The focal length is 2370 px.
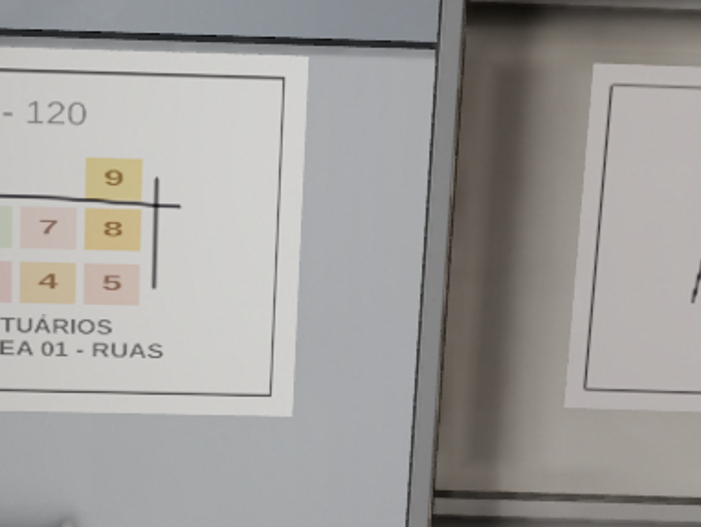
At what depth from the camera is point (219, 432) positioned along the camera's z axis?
4.112 feet

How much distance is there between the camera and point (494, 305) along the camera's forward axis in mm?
1406

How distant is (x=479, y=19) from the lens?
136.6cm

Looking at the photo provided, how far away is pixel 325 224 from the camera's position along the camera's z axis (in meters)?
1.225

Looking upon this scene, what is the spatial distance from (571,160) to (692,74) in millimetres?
84

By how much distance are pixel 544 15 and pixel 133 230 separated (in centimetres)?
29.8

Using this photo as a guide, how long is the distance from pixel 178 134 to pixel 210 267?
0.072 meters

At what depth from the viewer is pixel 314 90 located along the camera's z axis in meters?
1.204

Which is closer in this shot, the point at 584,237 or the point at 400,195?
the point at 400,195

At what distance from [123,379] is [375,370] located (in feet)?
0.434

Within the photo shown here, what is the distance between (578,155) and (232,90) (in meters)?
0.266

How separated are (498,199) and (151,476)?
276mm

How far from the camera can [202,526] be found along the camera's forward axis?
126.8cm

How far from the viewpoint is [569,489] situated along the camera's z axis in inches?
56.81

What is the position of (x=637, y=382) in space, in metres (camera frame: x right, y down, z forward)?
(0.172, 0.071, 1.425)

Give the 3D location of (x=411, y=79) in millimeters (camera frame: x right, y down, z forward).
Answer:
(31, -93, 1206)

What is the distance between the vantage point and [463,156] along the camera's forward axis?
1378 mm

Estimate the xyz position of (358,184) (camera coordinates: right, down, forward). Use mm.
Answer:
(4, -40, 1220)

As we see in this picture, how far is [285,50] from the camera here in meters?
1.198
